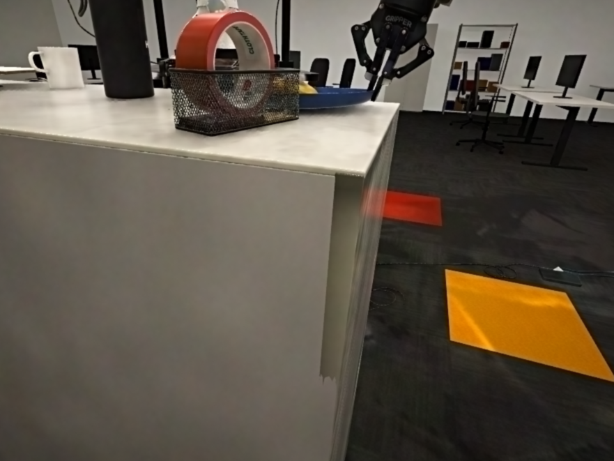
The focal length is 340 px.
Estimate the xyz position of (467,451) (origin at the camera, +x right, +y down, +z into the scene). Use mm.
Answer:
(510, 706, 1135)

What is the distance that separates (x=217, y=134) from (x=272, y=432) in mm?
354

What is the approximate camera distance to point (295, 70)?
1.323 ft

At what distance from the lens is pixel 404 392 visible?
131.4cm

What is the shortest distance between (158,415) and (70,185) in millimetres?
347

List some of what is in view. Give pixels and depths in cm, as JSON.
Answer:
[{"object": "white cup", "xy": [58, 75], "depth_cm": 68.4}, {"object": "blue plate", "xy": [357, 97], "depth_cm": 50.2}, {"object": "black bottle", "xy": [118, 58], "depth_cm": 54.3}, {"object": "red tape roll", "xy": [196, 41], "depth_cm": 30.8}]

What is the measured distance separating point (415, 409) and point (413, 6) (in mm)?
1254

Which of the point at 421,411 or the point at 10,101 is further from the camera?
the point at 421,411

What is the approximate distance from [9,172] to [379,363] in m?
1.377

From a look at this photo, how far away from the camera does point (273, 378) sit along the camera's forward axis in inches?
14.79

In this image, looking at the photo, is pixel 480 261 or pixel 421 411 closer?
pixel 421 411

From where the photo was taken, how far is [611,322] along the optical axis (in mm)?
1731

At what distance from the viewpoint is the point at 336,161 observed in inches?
10.63

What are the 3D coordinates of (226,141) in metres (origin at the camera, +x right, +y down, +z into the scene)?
(-0.076, -0.084, 0.316)

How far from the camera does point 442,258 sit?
7.191 feet

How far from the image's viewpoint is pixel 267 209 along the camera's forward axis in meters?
0.285

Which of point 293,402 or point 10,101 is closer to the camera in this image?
point 293,402

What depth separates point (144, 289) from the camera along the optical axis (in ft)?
1.238
